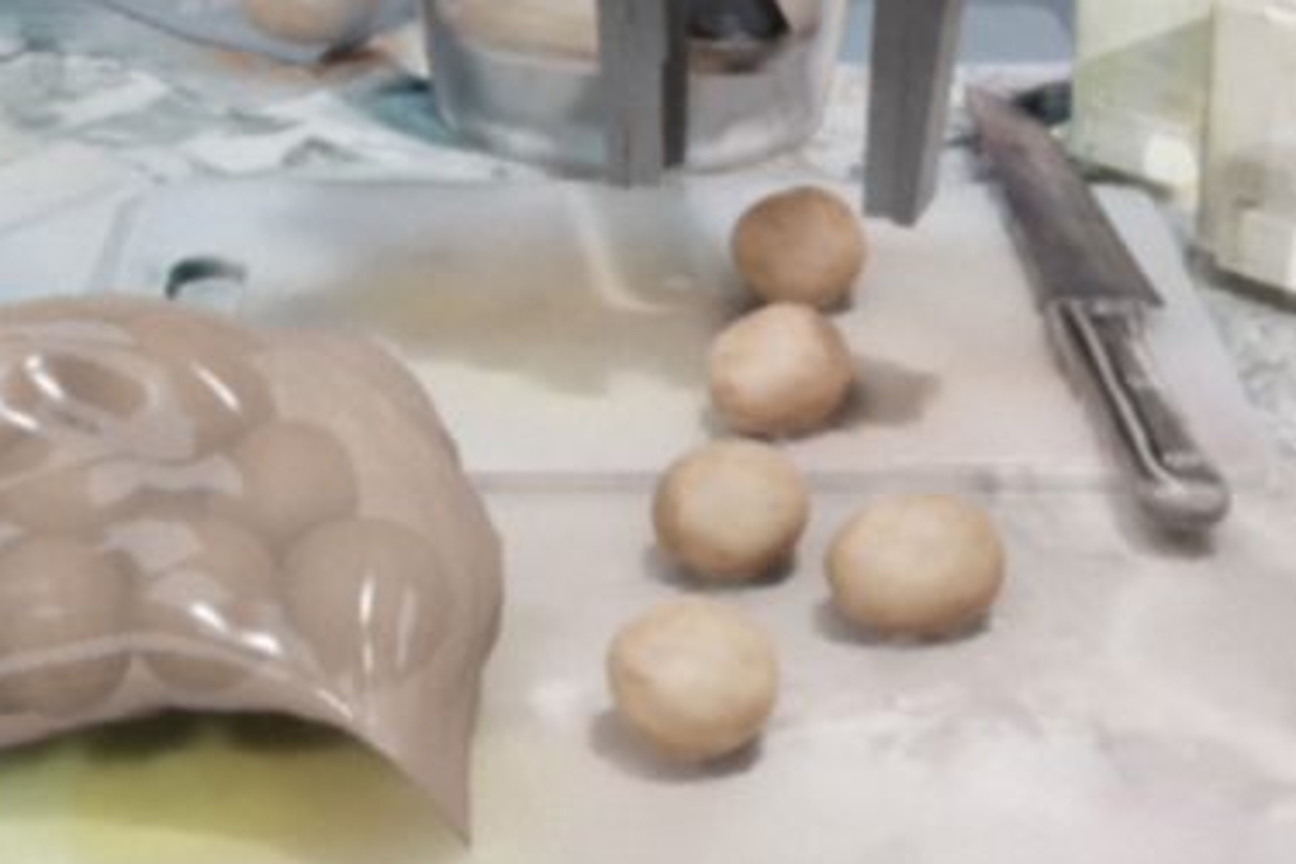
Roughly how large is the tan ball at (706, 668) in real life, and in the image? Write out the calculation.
Actual size ≈ 3.4 cm
Edges: (619, 712), (770, 636)
Size in the image = √((770 − 619)² + (712 − 636)²) = 169 px
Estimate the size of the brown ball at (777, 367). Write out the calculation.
Actual size ≈ 3.5 cm
Edges: (708, 391), (846, 345)
Size in the image = √((846 − 708)² + (391 − 345)²) = 145 px
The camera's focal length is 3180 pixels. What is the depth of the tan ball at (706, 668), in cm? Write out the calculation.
Distance = focal length × actual size / size in the image = 3180 × 3.4 / 169 = 64.0 cm
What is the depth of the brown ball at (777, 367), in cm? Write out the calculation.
Distance = focal length × actual size / size in the image = 3180 × 3.5 / 145 = 76.8 cm
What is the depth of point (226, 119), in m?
0.975
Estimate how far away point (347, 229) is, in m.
0.878
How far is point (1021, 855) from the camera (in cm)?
61.7
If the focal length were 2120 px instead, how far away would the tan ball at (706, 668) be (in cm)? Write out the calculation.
Distance = focal length × actual size / size in the image = 2120 × 3.4 / 169 = 42.7 cm
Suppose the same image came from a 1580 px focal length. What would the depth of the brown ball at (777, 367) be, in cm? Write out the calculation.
Distance = focal length × actual size / size in the image = 1580 × 3.5 / 145 = 38.1 cm
